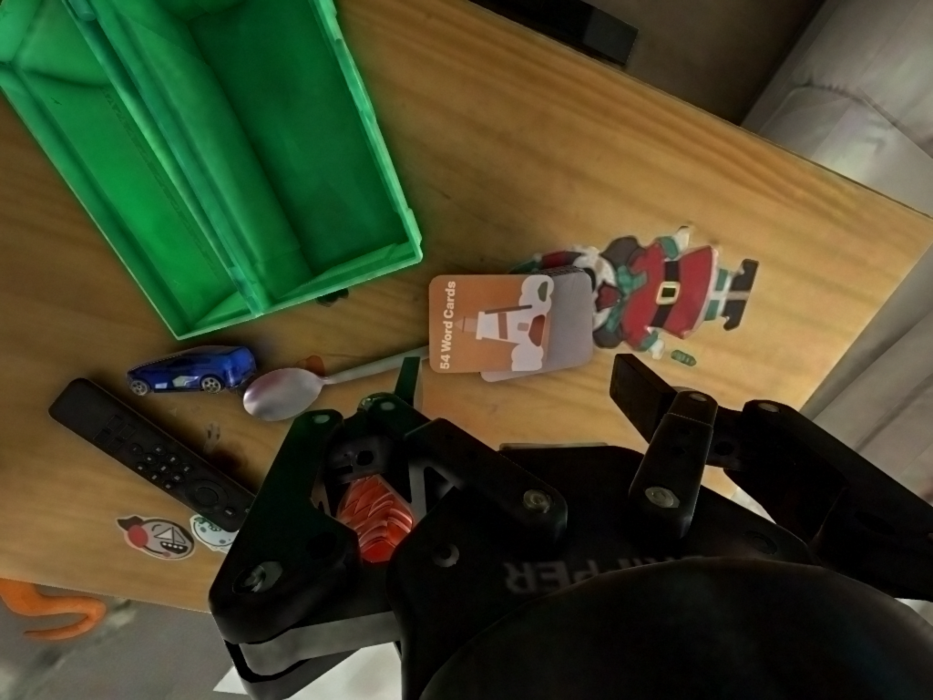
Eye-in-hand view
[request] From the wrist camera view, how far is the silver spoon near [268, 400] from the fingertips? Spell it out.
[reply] one hundred seventy-five millimetres
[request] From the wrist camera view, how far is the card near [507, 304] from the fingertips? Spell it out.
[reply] forty-five millimetres
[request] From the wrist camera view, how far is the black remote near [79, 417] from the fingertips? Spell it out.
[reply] two hundred ninety-six millimetres
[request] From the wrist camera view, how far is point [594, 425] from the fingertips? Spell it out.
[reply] one hundred thirty-four millimetres
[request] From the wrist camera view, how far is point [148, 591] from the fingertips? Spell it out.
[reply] four hundred six millimetres
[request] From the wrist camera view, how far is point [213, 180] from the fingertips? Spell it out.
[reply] one hundred fifty-four millimetres
